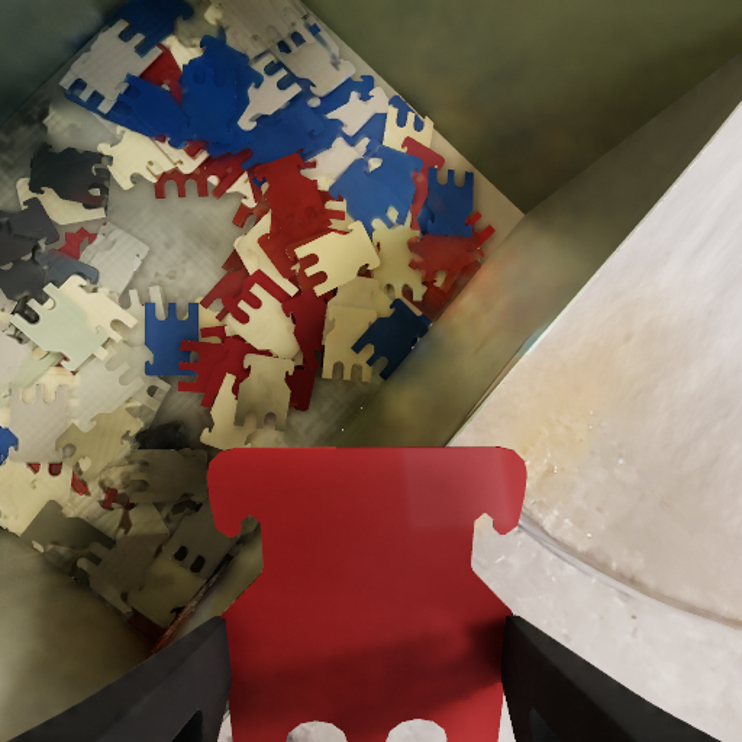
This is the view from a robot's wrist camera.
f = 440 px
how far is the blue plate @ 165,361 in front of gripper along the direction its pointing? 38.8 cm.
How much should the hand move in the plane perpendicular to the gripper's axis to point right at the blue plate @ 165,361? Left 21.9 cm, up 0.4 cm.
